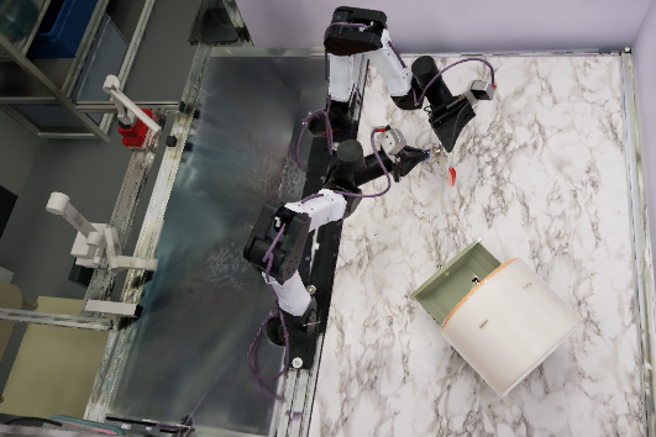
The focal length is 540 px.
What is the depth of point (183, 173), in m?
1.616
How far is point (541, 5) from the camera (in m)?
1.453
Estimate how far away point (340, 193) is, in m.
1.143
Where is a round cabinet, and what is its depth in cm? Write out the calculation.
Pixel: (517, 311)
Opposite edges: (453, 348), (534, 271)
Size in the image = √((534 − 453)² + (348 − 271)²) = 112 px
Physical size ≈ 22.6 cm
Distance = focal length × physical size ÷ size in the image = 540 × 22.6 ÷ 112 = 109.0 cm
